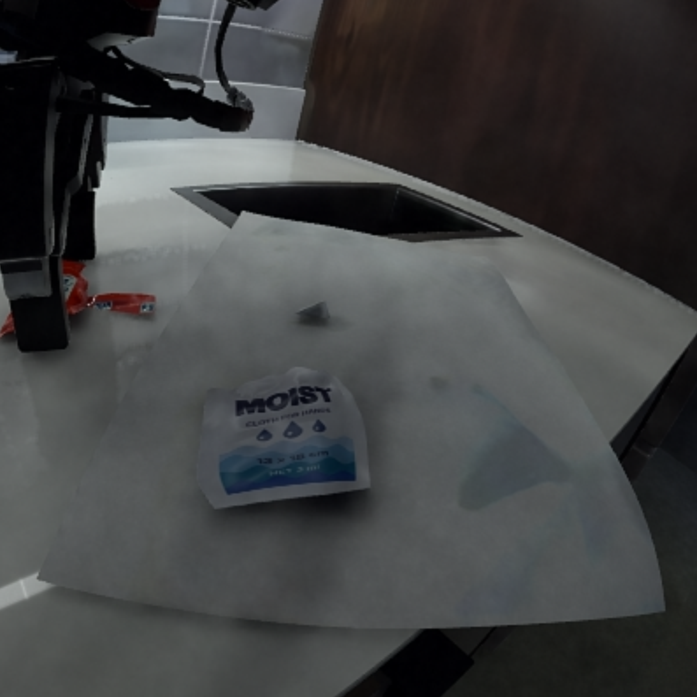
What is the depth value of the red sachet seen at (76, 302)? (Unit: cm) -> ~18.2 cm
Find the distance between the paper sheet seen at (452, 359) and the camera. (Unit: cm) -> ~19.5 cm
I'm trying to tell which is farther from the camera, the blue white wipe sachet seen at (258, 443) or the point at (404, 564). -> the blue white wipe sachet seen at (258, 443)
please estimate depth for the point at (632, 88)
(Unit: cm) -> ~37.3 cm
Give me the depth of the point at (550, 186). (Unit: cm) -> ~48.1 cm
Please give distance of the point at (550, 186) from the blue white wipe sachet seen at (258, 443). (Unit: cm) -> ~48.8 cm
